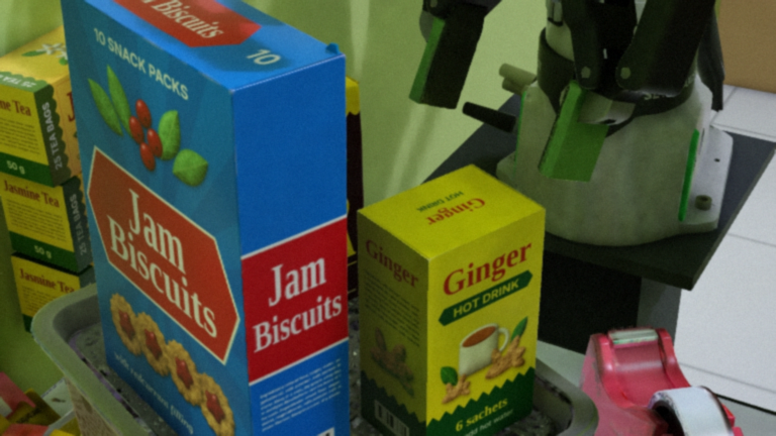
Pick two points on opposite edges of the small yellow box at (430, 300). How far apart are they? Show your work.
True span ≈ 8.0 cm
Opposite edges: (358, 300), (539, 300)
Span in the image = 539 − 358 = 181 px
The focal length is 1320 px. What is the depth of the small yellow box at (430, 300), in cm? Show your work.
Distance from the camera = focal length × true span / span in the image = 1320 × 8.0 / 181 = 58.3 cm
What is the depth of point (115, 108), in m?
0.545
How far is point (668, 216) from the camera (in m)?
1.013
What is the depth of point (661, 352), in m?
0.825
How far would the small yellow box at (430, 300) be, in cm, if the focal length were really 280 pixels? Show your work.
Distance from the camera = focal length × true span / span in the image = 280 × 8.0 / 181 = 12.4 cm
